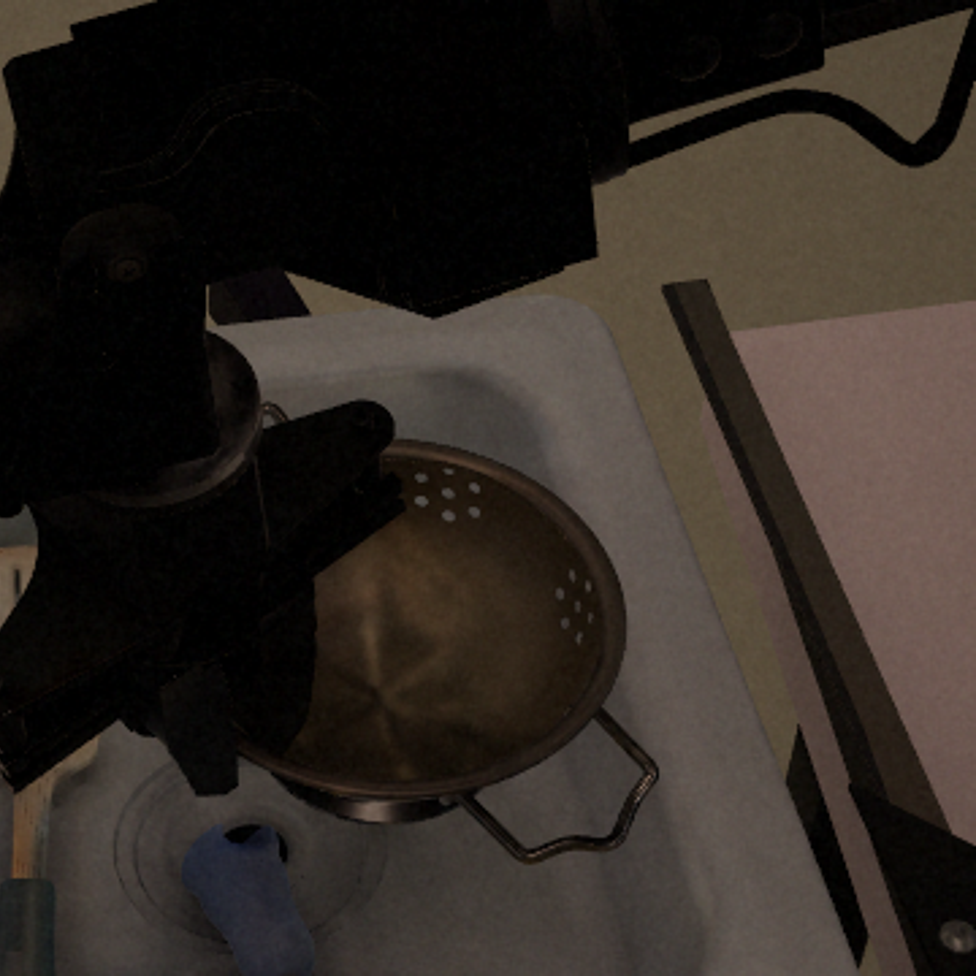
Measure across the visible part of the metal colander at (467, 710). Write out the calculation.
Physical size ~ 7.7 cm
Opposite edges: (406, 824), (575, 512)
Size in the image = sqrt((575 - 406)**2 + (824 - 512)**2) = 355 px
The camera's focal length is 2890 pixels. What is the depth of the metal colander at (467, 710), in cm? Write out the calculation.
Distance = focal length * physical size / size in the image = 2890 * 7.7 / 355 = 62.7 cm
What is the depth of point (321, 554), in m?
0.581
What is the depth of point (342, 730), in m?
0.632
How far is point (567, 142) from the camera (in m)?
0.436
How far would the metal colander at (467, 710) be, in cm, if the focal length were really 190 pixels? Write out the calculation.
Distance = focal length * physical size / size in the image = 190 * 7.7 / 355 = 4.1 cm
